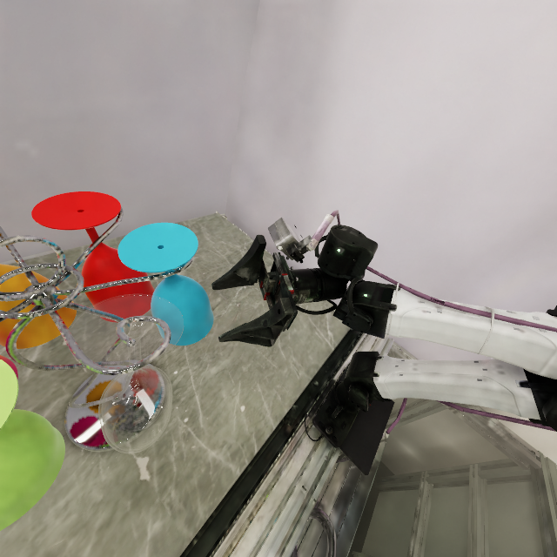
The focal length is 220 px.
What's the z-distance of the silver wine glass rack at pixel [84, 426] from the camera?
349mm
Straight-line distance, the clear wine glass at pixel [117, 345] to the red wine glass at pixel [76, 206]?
191mm
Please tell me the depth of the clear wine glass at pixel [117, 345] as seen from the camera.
149mm
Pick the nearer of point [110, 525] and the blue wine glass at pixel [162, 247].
The blue wine glass at pixel [162, 247]
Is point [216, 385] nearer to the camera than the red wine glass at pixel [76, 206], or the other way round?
The red wine glass at pixel [76, 206]
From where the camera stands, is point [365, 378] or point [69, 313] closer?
Point [69, 313]
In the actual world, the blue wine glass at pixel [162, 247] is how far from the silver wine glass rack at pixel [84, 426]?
352mm
